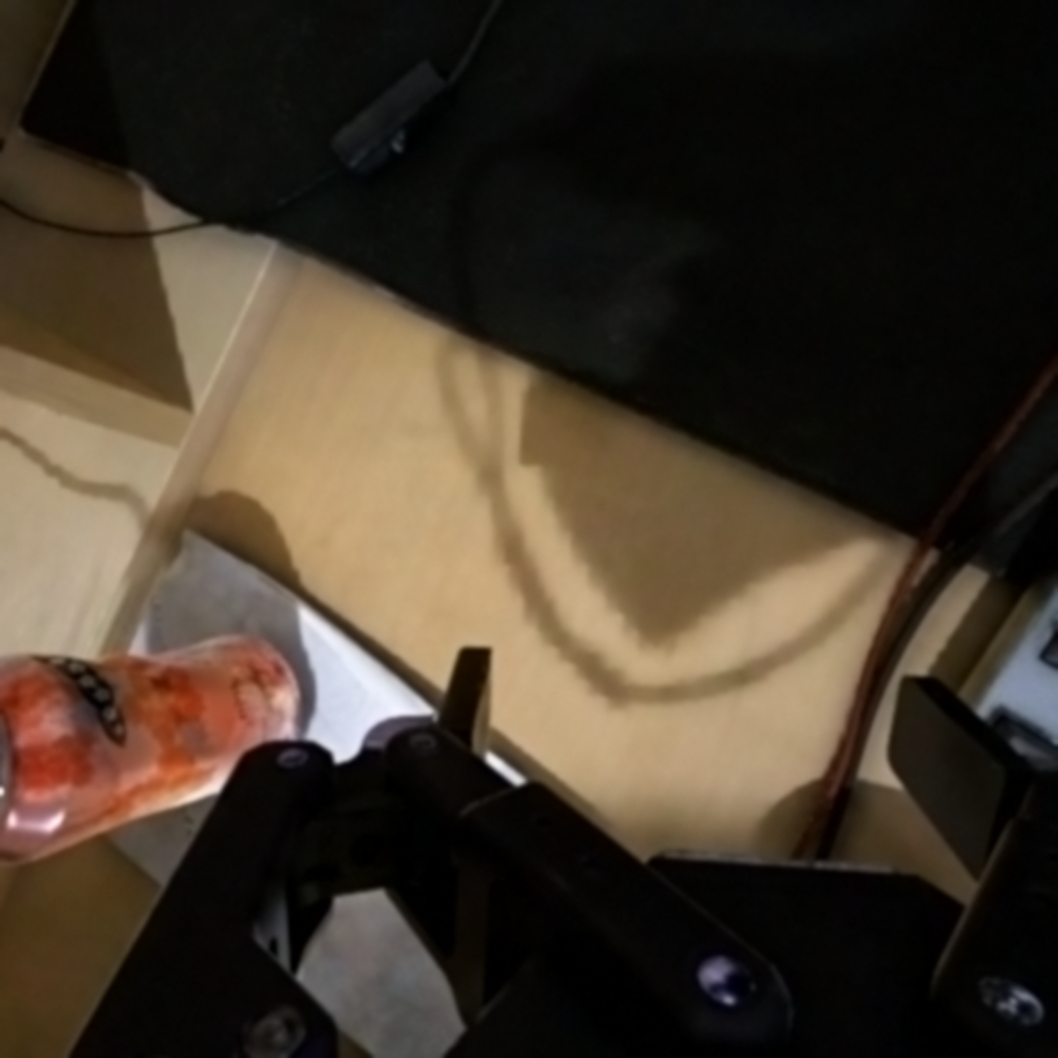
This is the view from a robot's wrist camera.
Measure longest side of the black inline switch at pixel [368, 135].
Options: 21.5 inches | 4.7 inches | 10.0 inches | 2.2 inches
2.2 inches
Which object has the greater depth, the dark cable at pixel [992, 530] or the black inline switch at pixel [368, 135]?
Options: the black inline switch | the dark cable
the black inline switch
